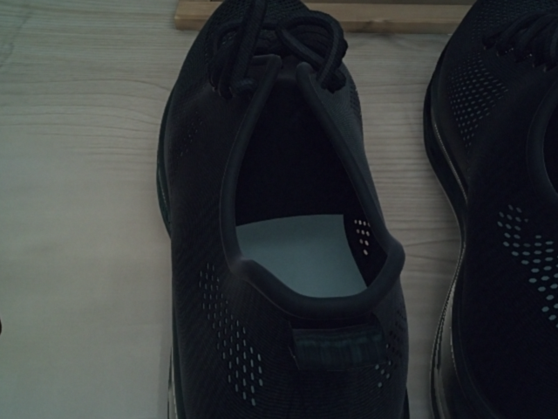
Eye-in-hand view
Comparing how far the spot at pixel (542, 101) and the spot at pixel (123, 187) are from the camera, the farther is the spot at pixel (123, 187).
Of the spot at pixel (180, 278) and the spot at pixel (53, 88), the lower depth value goes to the spot at pixel (180, 278).
The depth of the spot at pixel (147, 89) is 35 centimeters.
In the depth comparison of the spot at pixel (223, 207) and the spot at pixel (453, 216), the closer one is the spot at pixel (223, 207).
The distance of the spot at pixel (53, 88) from the spot at pixel (147, 89) is about 6 centimeters.
